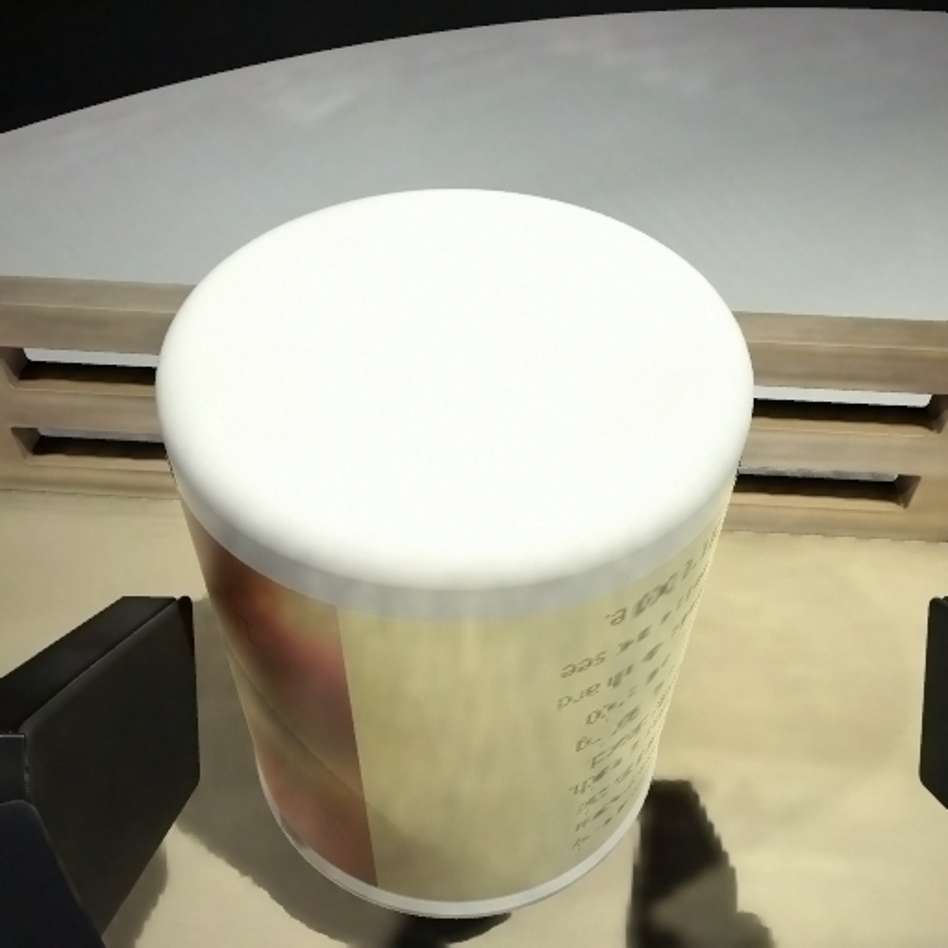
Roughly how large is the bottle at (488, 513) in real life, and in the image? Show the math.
Real size ~ 8.2 cm
Opposite edges: (396, 192), (591, 869)
Size in the image = sqrt((591 - 396)**2 + (869 - 192)**2) = 705 px
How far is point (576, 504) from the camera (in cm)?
7.2
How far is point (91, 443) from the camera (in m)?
0.201
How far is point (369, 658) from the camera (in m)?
0.079
